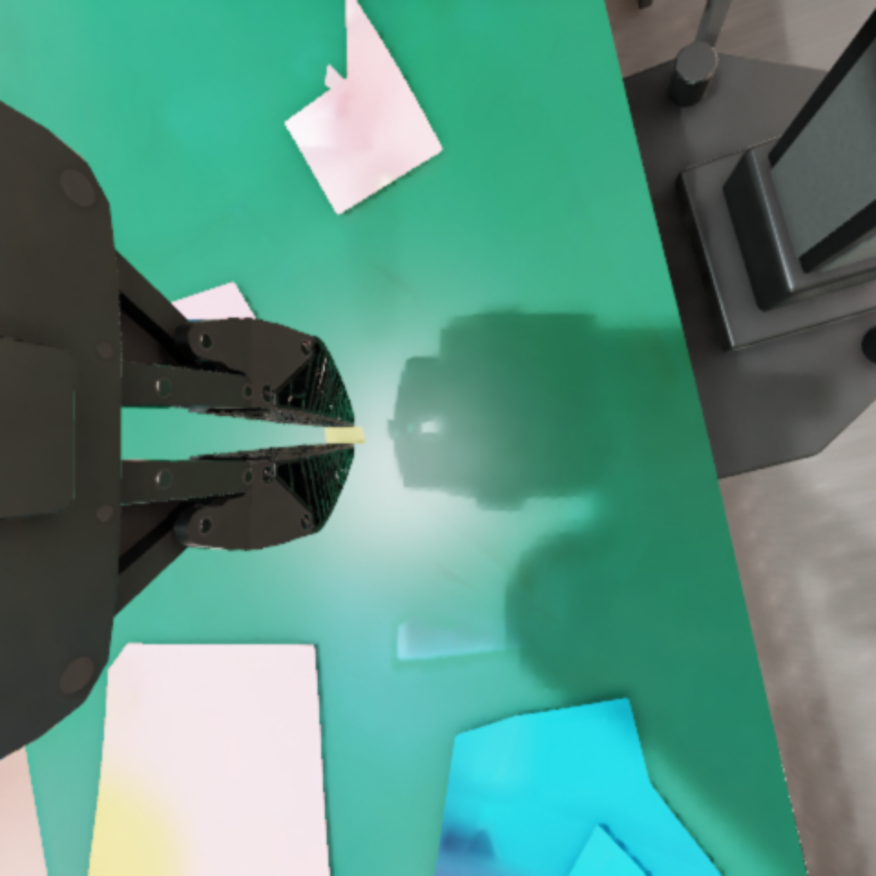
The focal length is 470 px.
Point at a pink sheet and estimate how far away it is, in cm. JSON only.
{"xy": [369, 117], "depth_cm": 23.0}
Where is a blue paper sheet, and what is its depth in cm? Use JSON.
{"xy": [510, 814], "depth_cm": 22.3}
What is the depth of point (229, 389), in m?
0.112
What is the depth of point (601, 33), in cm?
21.8
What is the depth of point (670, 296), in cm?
21.4
